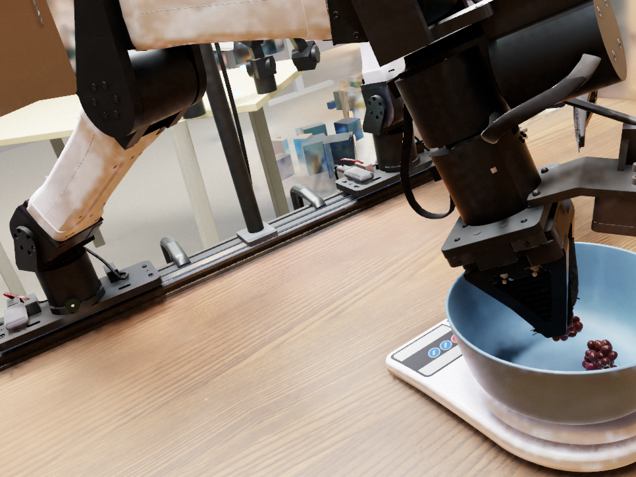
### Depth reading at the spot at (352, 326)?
I'd say 64.0 cm.

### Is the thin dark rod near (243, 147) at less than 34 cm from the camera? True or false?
false

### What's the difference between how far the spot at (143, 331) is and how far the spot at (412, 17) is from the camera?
38.9 cm behind.

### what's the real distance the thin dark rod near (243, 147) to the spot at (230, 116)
Looks like 5.5 cm.

